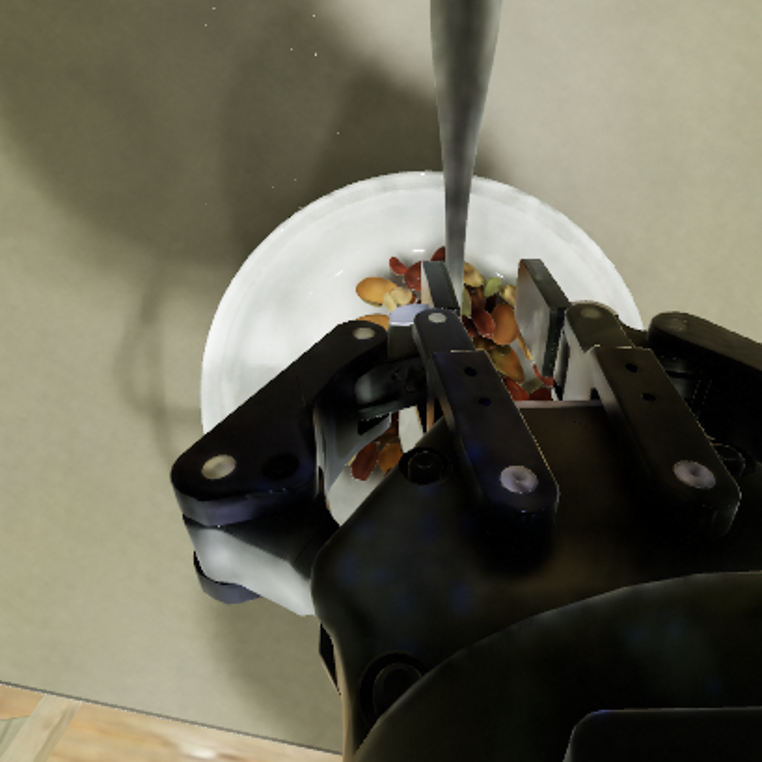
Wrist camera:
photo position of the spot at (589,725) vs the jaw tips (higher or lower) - lower
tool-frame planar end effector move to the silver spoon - 0.00 m left, 0.07 m up
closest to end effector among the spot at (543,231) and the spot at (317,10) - the spot at (543,231)
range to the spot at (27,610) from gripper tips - 0.29 m
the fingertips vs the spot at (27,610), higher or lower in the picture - higher
